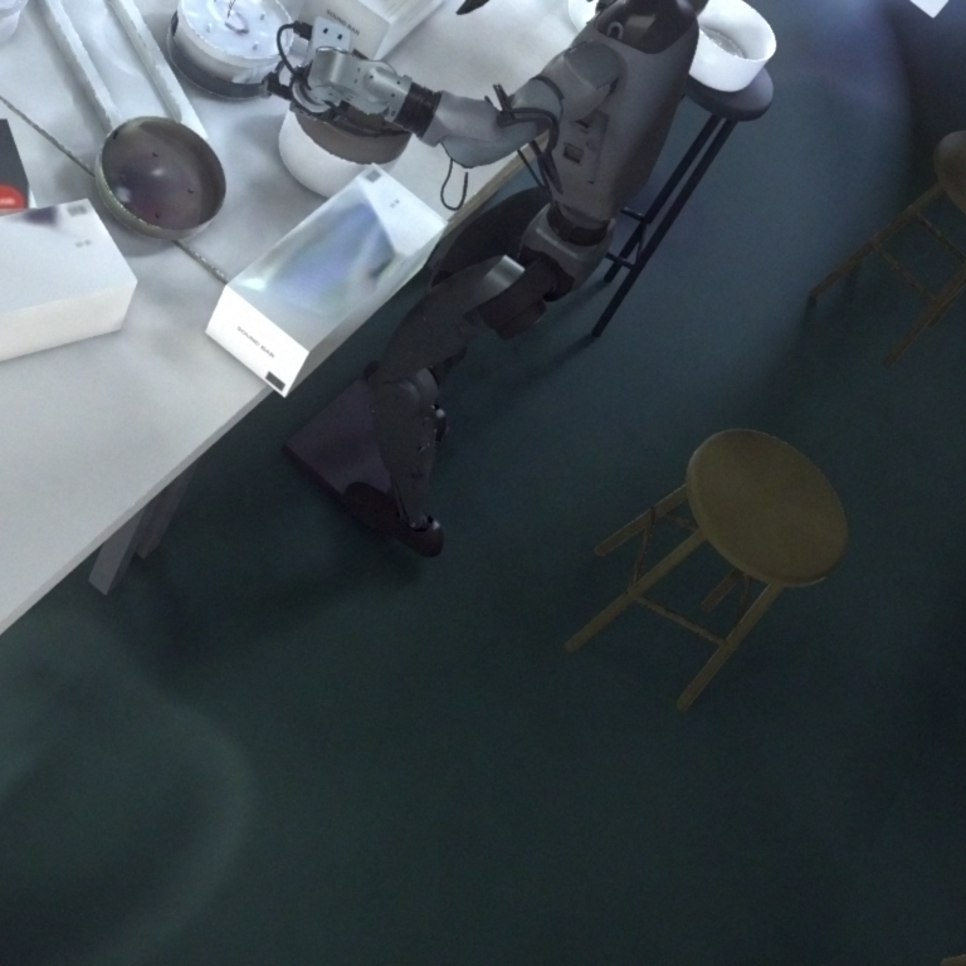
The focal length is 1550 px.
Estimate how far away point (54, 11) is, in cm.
217.0
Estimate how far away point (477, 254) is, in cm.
261.0
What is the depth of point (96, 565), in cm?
252.0
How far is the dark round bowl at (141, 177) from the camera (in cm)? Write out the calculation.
Physical size ≈ 17.6 cm
Edges: (104, 141), (216, 215)
Size in pixels = √((216 − 104)² + (215 − 141)²) = 134 px
Distance from the camera = focal length × physical size / size in pixels = 1550 × 17.6 / 134 = 203.6 cm
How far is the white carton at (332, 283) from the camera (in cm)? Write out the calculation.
Physical size ≈ 15.9 cm
Edges: (286, 234), (366, 319)
Size in pixels = √((366 − 286)² + (319 − 234)²) = 117 px
Distance from the camera = focal length × physical size / size in pixels = 1550 × 15.9 / 117 = 210.6 cm
